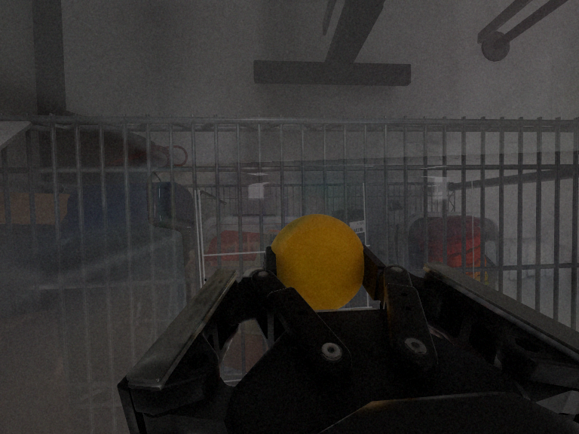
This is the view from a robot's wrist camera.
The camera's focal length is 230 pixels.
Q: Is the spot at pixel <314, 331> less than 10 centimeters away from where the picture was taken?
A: Yes.
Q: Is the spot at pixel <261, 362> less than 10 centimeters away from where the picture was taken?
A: Yes.
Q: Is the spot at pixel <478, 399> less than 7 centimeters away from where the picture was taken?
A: Yes.
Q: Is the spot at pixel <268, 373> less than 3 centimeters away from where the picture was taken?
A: No.
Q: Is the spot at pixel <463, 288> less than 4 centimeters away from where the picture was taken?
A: No.
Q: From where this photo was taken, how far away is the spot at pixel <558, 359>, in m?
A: 0.069
